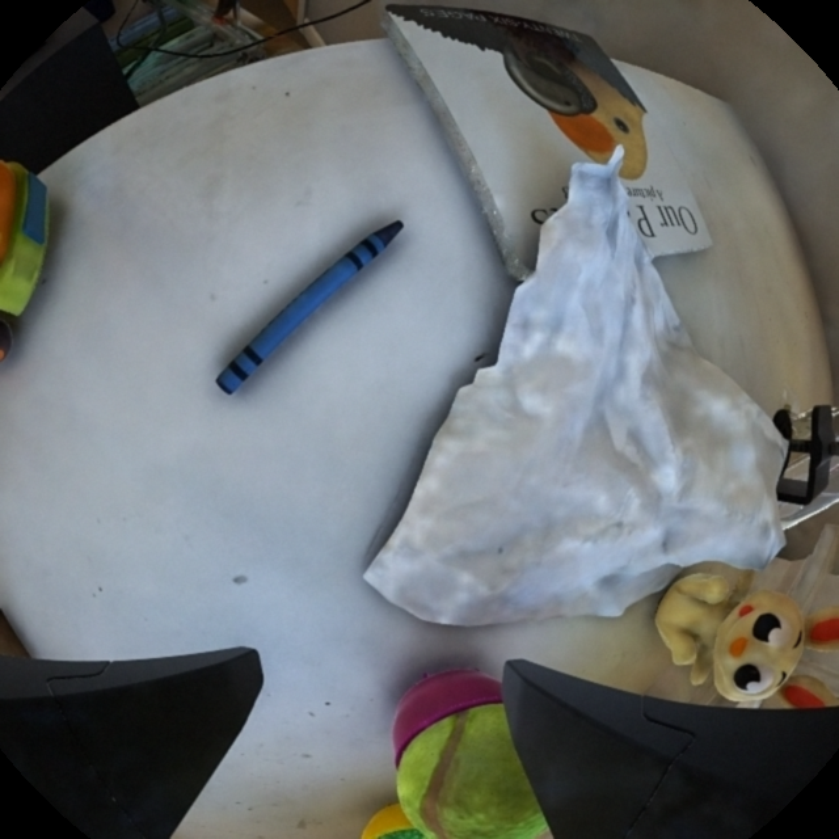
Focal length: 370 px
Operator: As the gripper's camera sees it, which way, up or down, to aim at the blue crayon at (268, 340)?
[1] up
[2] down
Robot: 1
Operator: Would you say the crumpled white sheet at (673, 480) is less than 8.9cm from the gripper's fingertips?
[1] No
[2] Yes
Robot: 1
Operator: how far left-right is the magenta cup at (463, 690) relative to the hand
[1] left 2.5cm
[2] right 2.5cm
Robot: 2
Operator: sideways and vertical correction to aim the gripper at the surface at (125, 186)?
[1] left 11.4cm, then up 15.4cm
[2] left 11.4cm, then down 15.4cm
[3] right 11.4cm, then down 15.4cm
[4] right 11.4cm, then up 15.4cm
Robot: 1
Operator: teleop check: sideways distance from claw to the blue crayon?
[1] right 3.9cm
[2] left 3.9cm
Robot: 2
